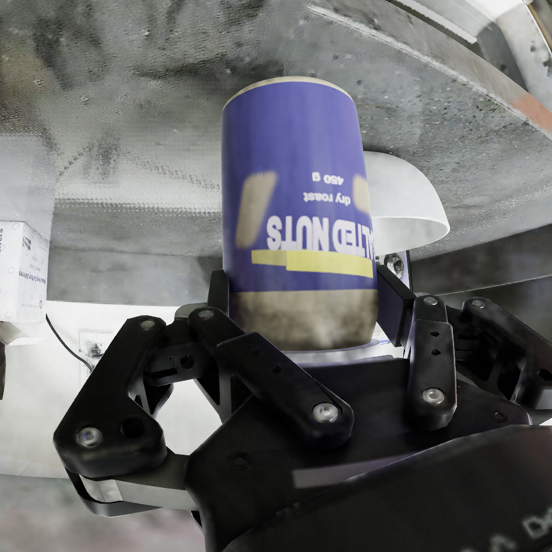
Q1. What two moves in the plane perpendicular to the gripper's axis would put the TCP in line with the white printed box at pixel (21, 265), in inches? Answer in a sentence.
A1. The gripper should go 12.8 in to the left and 4.5 in down.

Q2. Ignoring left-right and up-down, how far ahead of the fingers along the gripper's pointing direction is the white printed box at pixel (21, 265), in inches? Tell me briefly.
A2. 11.2 in in the pointing direction.

